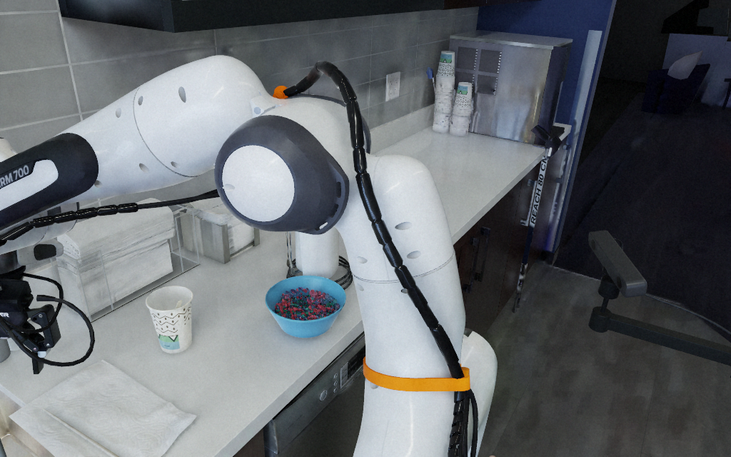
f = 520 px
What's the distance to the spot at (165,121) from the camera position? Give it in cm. 50.5
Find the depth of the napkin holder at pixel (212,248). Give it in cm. 137.4
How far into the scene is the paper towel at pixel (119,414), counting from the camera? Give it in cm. 90.3
